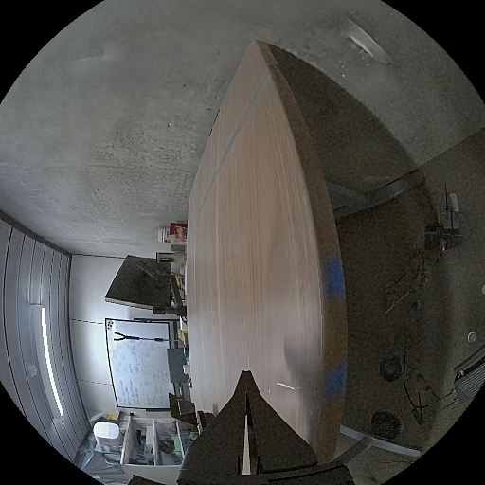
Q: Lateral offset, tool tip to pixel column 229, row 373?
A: left: 0.8 inches
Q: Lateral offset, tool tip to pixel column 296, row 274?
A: right: 1.3 inches
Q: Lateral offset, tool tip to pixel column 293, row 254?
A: right: 1.3 inches
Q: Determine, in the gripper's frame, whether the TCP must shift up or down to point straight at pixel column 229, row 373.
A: down
